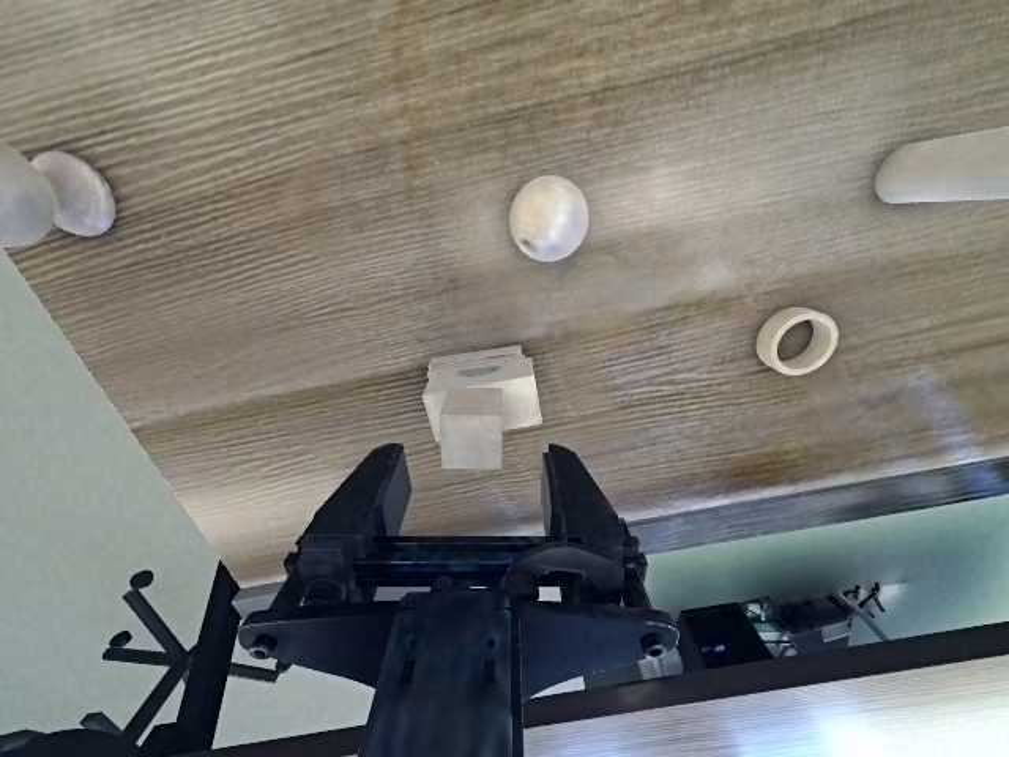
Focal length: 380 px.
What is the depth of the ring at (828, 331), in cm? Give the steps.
True size ≈ 4.4 cm
Edges: (764, 324), (829, 356)
Size in pixels = √((829 - 764)² + (356 - 324)²) = 72 px
Distance = focal length · true size / size in pixels = 380 · 4.4 / 72 = 23.2 cm
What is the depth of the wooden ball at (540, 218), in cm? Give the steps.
True size ≈ 4.0 cm
Edges: (509, 218), (588, 218)
Size in pixels = 588 - 509 = 79 px
Distance = focal length · true size / size in pixels = 380 · 4.0 / 79 = 19.2 cm
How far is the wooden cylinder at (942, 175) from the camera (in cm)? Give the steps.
True size ≈ 3.0 cm
Edges: (941, 138), (943, 201)
Size in pixels = √((943 - 941)² + (201 - 138)²) = 63 px
Distance = focal length · true size / size in pixels = 380 · 3.0 / 63 = 18.1 cm
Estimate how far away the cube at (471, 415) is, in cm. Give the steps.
True size ≈ 4.1 cm
Edges: (471, 387), (471, 468)
Size in pixels = 468 - 387 = 81 px
Distance = focal length · true size / size in pixels = 380 · 4.1 / 81 = 19.2 cm
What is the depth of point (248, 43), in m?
0.194
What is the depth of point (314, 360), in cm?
26.0
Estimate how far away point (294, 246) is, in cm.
23.2
